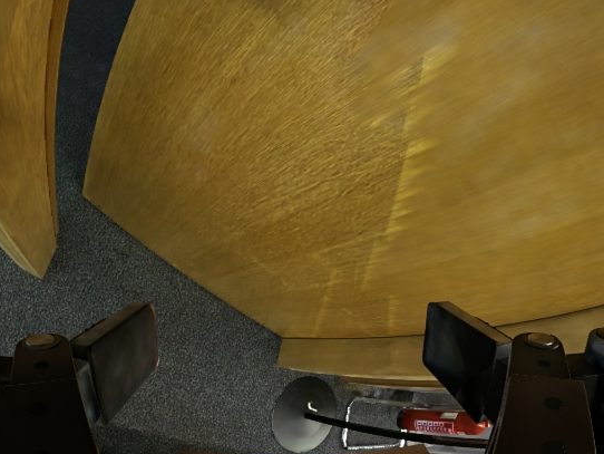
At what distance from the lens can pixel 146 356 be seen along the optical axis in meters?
0.083

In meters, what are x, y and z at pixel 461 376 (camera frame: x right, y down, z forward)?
(0.042, 0.039, 0.072)

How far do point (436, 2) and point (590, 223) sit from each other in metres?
0.378

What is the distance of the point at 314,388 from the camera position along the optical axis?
4.217 feet

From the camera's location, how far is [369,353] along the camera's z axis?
91.1 cm

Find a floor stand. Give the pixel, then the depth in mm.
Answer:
[299,430], 1177 mm

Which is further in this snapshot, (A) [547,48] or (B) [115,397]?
(A) [547,48]

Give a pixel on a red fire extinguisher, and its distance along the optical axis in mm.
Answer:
[439,423], 1159 mm

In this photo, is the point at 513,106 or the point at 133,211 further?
the point at 133,211

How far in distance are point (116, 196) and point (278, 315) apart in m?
0.622

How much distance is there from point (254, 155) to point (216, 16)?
0.729 feet

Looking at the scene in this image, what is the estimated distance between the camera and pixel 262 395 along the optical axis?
3.713ft

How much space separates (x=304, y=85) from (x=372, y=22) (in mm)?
116

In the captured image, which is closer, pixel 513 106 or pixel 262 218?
pixel 513 106

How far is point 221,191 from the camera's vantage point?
1.956 feet

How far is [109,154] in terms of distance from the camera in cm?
63.2

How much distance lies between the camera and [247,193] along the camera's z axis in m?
0.573

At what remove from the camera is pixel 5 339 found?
0.622 metres

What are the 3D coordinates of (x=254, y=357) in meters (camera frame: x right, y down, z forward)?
(-0.174, 0.495, 1.158)
